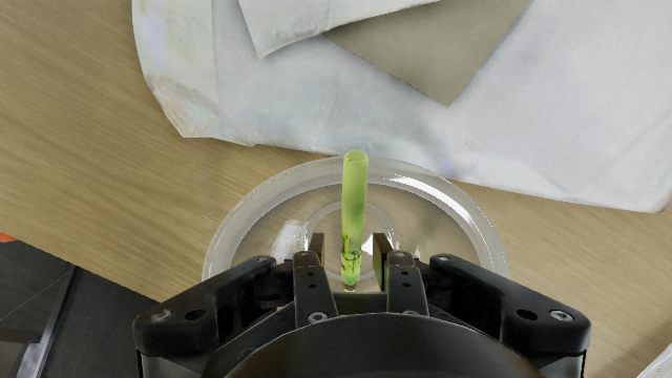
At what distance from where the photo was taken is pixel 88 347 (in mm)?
1218

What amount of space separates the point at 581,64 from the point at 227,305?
21.2 cm

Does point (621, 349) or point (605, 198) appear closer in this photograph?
point (605, 198)

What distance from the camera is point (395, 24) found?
0.500ft

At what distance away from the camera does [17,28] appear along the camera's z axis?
18.8 centimetres

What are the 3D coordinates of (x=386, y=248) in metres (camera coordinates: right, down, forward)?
(0.027, 0.031, 0.149)

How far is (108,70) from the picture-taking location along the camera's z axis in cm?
19.6

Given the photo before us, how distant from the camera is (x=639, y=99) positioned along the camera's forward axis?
0.158 meters

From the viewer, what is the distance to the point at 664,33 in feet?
0.476

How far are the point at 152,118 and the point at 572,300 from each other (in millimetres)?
379

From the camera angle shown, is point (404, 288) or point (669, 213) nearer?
point (404, 288)

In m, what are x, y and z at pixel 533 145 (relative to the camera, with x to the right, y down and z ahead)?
(0.122, -0.027, 0.176)

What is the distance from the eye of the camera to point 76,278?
110.4cm

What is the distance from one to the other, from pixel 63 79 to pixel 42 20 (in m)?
0.036

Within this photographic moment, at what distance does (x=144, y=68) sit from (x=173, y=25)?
0.032 metres

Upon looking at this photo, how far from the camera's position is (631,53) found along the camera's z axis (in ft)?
0.494

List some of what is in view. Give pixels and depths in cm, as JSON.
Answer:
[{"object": "yellow green highlighter pen", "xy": [352, 200], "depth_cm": 13.4}]

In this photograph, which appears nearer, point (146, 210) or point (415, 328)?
point (415, 328)
